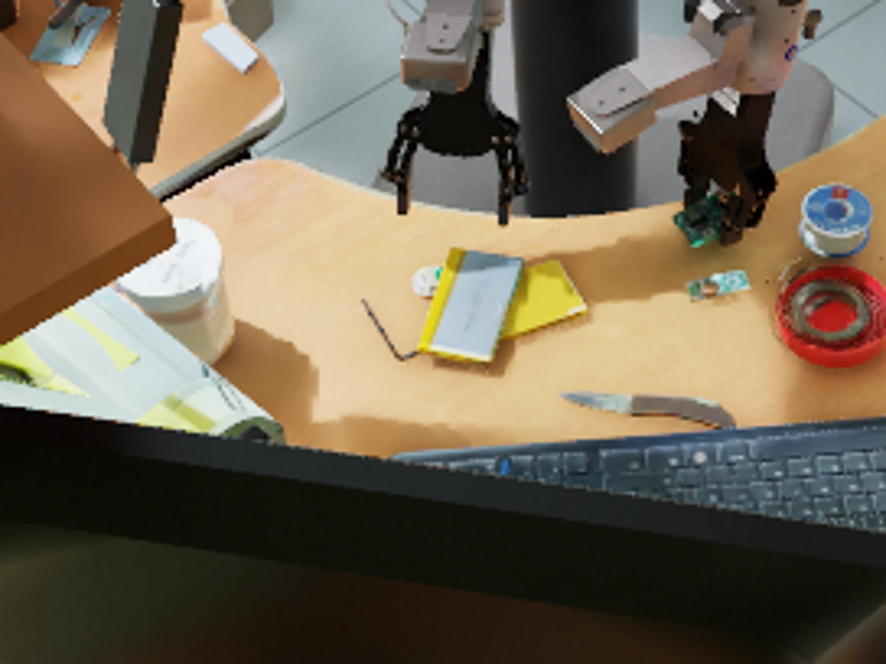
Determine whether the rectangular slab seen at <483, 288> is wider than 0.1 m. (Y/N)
N
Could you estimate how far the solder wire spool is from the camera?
1.47 m
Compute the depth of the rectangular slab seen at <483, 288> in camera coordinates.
1.48 m
